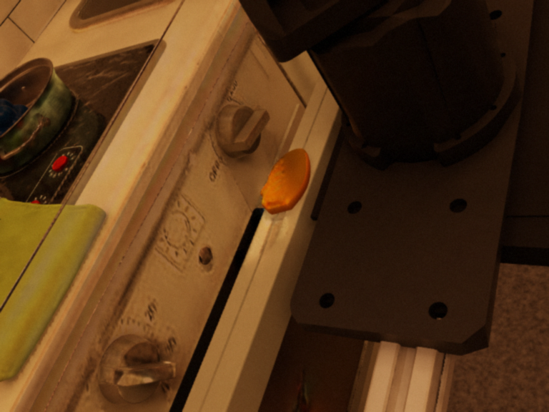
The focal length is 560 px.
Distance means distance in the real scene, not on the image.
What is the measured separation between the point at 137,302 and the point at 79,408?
0.07 metres

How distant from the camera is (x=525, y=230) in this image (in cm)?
18.3

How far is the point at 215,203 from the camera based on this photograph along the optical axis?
0.40 meters

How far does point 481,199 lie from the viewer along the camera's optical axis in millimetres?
191

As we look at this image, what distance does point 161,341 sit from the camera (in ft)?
1.17

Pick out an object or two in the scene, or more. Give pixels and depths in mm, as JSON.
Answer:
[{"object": "pot", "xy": [43, 114], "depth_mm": 394}, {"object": "oven knob", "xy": [127, 374], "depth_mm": 304}]

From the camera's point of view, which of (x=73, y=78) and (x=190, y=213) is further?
(x=73, y=78)

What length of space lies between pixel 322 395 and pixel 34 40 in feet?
1.50

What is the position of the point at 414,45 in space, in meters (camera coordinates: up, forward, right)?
(0.049, 0.172, 0.043)

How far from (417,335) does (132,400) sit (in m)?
0.20

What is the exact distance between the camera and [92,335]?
12.36 inches

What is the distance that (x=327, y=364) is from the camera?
527 mm

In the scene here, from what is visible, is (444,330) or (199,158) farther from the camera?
(199,158)

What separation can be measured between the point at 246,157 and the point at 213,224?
65mm

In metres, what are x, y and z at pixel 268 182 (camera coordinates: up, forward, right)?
(0.011, 0.257, -0.003)

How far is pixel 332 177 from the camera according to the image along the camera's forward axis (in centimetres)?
23.3

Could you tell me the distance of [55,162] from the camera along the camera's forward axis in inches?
14.95
